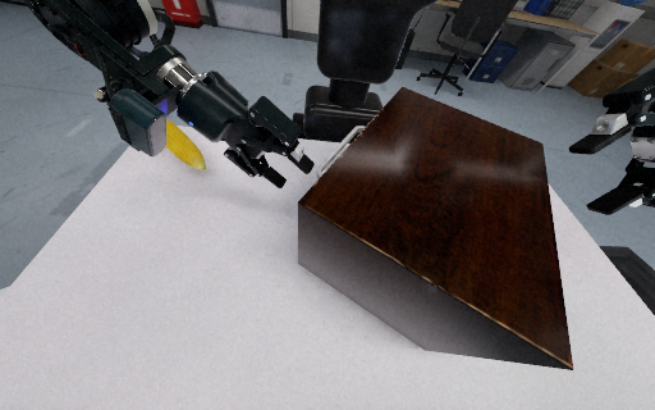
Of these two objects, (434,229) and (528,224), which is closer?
(434,229)

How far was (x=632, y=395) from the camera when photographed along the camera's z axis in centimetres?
31.8

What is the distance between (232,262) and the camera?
0.353 m

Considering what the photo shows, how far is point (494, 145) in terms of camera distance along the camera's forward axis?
300mm

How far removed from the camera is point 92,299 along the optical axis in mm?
297

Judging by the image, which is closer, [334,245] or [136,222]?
[334,245]

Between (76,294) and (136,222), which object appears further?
(136,222)

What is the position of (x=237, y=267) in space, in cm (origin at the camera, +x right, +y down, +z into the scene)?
(-16.4, 11.3, 34.9)

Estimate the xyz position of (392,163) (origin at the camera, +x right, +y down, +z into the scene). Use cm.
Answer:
(8.3, -5.3, 24.7)

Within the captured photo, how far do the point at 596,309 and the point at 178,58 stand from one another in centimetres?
82.8

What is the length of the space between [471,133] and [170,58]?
0.417 metres

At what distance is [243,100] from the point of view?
9.59 inches

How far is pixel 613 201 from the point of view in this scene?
0.229m

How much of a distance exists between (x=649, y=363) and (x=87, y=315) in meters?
0.947

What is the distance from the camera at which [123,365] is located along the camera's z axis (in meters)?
0.262

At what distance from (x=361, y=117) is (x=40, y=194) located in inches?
74.65

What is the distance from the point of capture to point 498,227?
0.211m

